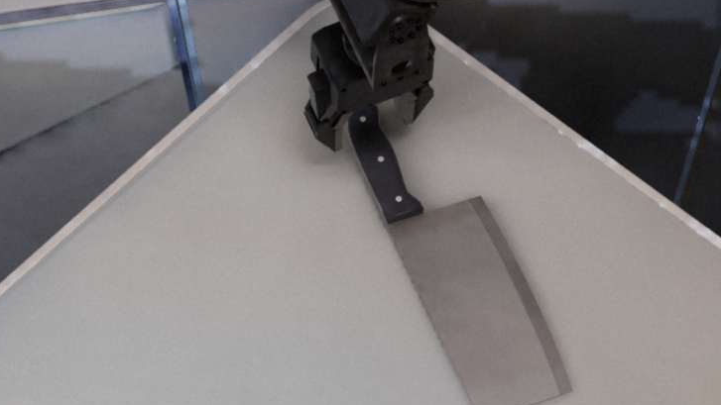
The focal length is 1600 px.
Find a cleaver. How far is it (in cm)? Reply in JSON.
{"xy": [469, 275], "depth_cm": 127.4}
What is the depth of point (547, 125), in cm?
134.0
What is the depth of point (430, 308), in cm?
126.4
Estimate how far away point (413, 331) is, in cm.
126.5
